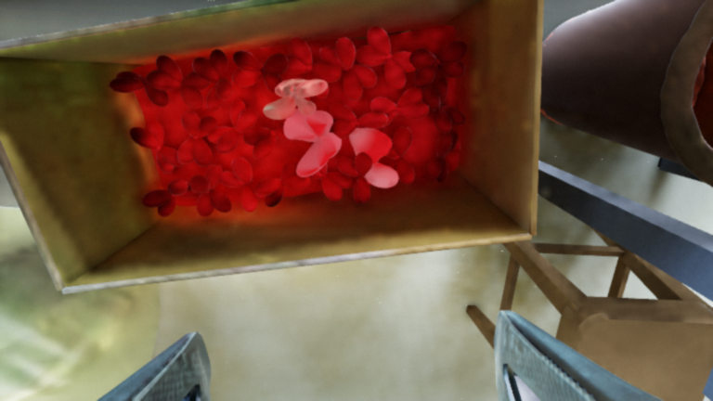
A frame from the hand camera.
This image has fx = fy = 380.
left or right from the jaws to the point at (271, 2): left
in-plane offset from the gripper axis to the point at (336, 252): left: 0.4 in, then down: 9.0 in
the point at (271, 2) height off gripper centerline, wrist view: up: 3.5 in
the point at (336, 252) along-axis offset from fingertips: 15.2 in
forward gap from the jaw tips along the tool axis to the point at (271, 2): 16.2 in
